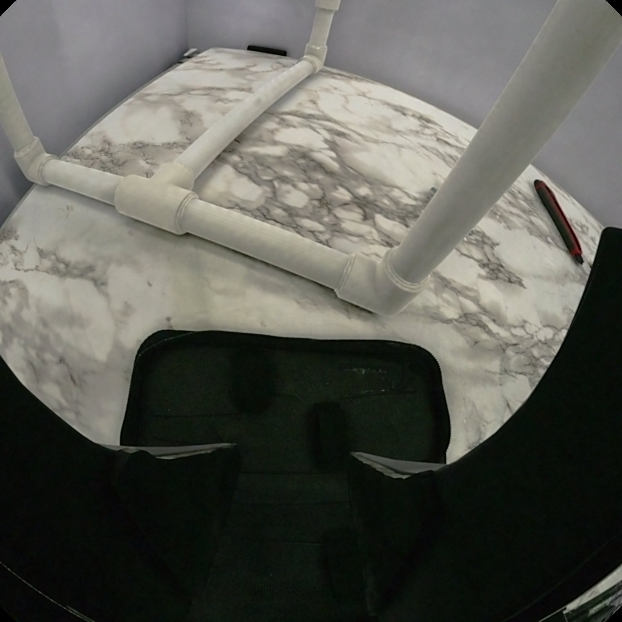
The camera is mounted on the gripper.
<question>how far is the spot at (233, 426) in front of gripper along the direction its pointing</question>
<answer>Close to 5.2 centimetres.</answer>
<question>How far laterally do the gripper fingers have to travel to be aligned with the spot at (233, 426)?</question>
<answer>That's 3.8 centimetres to the left.</answer>
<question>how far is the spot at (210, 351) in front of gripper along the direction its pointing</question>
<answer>About 8.0 centimetres along the axis.</answer>
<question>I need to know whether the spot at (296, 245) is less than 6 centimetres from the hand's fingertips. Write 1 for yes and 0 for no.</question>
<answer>0</answer>
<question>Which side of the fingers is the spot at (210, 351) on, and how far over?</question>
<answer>Around 5.5 centimetres to the left.</answer>
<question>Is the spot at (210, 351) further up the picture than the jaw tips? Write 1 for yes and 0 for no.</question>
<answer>1.</answer>
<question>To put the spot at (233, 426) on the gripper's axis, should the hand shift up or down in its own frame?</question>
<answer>The gripper should go down.</answer>
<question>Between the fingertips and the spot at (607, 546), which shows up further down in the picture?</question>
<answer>The spot at (607, 546) is further down in the picture.</answer>
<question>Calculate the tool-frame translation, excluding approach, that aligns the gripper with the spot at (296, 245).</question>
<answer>The gripper should go 0.1 centimetres to the left and 6.0 centimetres up.</answer>
